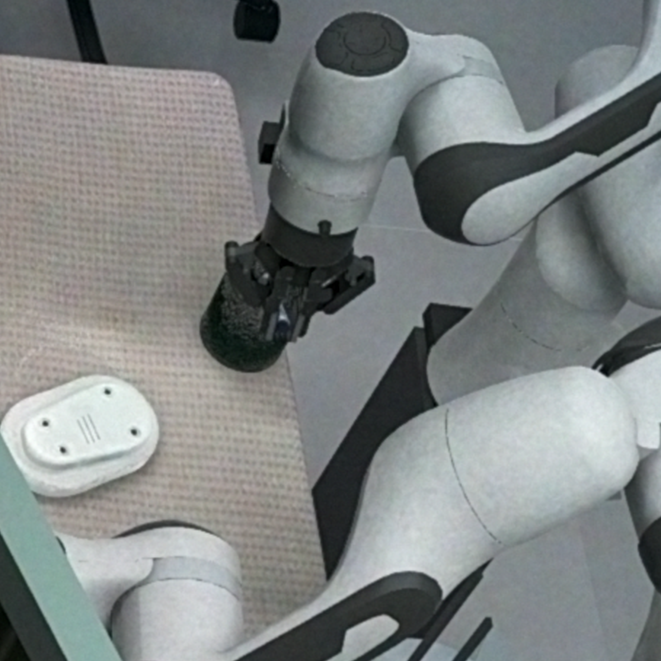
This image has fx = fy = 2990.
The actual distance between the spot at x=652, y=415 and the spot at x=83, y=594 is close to 0.8 metres.
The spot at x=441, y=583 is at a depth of 2.1 metres.
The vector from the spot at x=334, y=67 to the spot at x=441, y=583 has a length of 0.5 metres.
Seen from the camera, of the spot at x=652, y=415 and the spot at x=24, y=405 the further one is the spot at x=24, y=405.
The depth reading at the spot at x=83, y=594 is 1.3 metres.
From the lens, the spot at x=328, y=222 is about 2.4 metres away.
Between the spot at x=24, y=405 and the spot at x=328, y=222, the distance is 0.4 metres.
